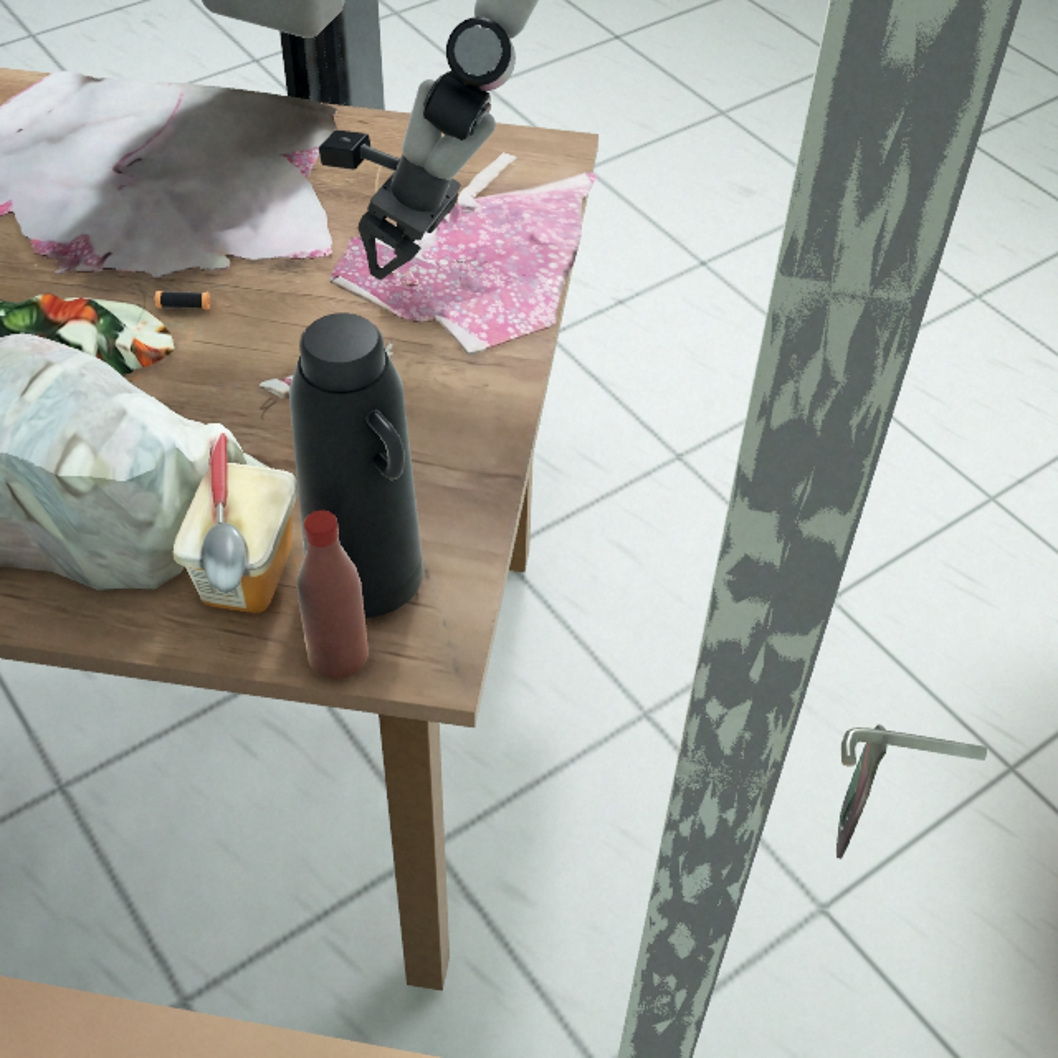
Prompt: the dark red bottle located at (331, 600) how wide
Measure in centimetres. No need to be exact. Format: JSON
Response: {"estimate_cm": 5}

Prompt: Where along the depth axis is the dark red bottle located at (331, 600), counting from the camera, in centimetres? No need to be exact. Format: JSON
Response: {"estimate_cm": 116}

